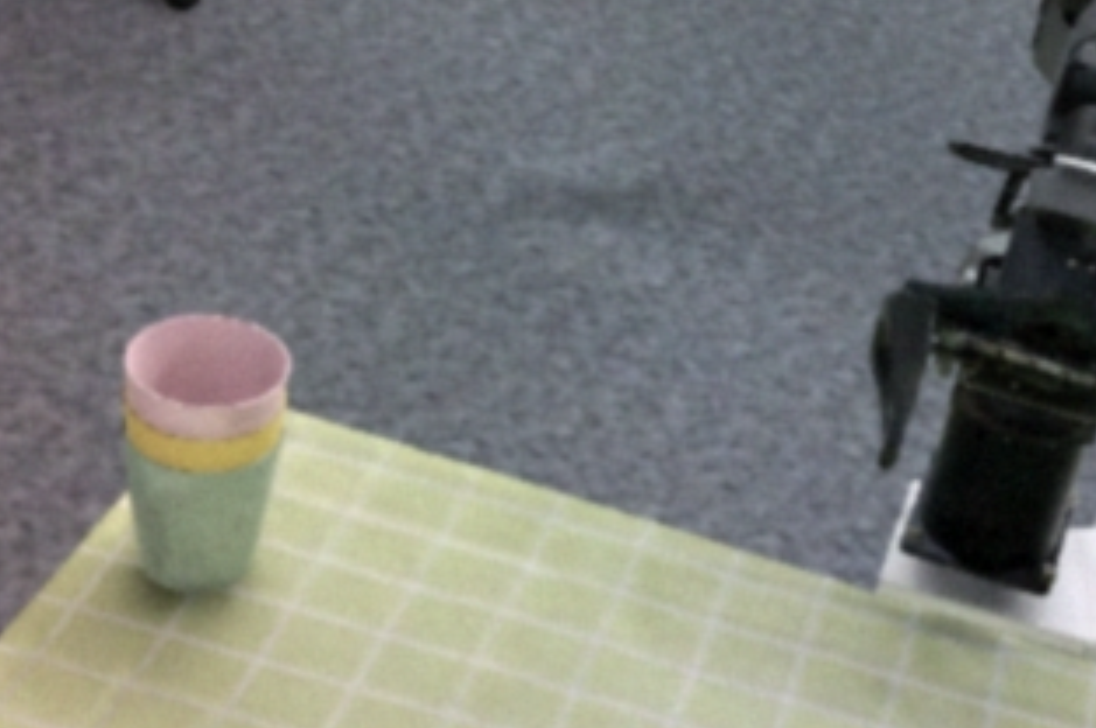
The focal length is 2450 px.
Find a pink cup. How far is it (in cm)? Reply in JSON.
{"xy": [225, 383], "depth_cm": 118.7}
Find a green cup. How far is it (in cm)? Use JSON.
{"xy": [194, 509], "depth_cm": 114.4}
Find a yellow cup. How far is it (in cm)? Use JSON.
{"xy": [218, 456], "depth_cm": 112.8}
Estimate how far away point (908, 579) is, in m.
1.27
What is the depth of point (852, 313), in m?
2.90
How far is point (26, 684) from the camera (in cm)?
111.6
